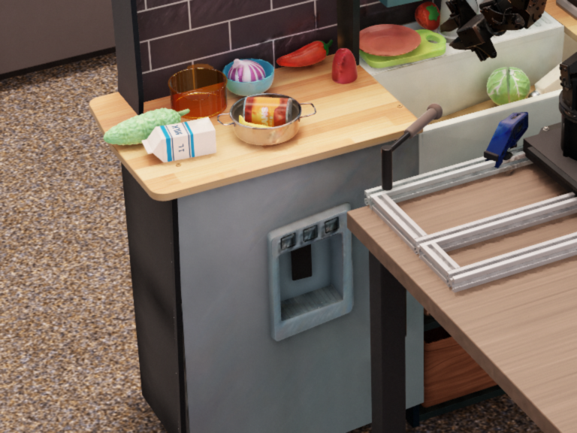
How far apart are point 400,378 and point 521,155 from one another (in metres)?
0.334

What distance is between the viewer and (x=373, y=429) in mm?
2821

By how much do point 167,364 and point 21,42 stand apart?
45.90 inches

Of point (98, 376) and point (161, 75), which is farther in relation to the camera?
point (98, 376)

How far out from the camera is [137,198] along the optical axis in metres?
2.978

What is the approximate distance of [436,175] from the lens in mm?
2703

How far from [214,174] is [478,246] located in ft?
1.266

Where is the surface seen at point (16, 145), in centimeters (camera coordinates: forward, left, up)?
(389.7, 51.0, 13.3)

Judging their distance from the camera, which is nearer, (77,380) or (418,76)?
(418,76)

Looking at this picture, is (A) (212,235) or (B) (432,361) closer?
(A) (212,235)

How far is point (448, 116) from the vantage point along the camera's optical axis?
10.047 ft

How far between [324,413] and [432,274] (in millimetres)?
564

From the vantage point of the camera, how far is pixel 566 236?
2.562m

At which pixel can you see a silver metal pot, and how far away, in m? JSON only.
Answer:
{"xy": [243, 130], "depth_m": 2.808}

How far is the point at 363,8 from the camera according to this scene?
3.057m

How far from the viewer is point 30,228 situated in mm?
3649

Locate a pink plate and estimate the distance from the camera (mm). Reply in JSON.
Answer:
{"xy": [373, 43], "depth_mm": 3024}

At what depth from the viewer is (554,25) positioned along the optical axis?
308.3 cm

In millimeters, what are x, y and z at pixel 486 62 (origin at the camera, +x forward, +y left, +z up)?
(3054, -290, 225)
